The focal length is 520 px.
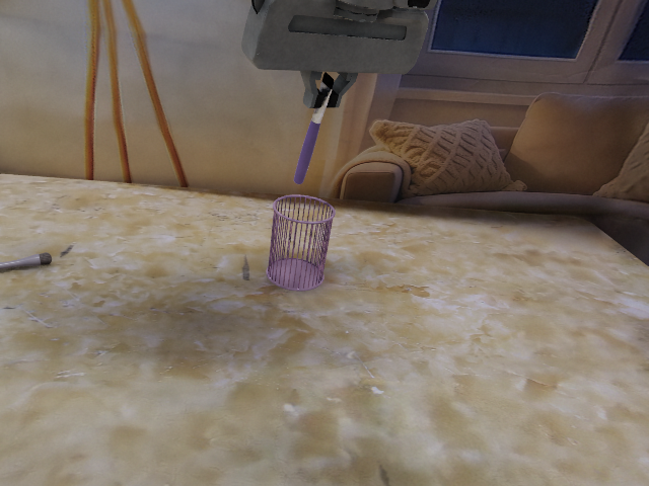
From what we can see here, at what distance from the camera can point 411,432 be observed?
0.488 metres

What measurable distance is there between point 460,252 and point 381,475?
0.455 m

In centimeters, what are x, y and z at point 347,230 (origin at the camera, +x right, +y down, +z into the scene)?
(3.7, -2.0, 83.8)

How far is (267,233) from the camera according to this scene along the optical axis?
0.790m

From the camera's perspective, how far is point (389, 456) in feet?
1.514

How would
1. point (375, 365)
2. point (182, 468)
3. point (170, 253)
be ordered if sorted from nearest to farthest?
point (182, 468), point (375, 365), point (170, 253)

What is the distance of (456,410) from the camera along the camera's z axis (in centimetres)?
52.2

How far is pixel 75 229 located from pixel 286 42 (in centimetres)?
41.9

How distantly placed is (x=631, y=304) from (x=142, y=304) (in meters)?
0.673

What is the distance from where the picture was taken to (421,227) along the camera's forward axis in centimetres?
88.7

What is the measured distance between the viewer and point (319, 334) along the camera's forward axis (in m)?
0.596

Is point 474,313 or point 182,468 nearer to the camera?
point 182,468

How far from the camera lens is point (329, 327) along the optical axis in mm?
610

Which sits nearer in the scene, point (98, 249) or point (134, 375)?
point (134, 375)

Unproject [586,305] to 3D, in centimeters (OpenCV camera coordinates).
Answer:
(37.0, 8.8, 73.8)

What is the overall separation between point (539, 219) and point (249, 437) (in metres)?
0.749

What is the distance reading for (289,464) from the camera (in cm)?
44.0
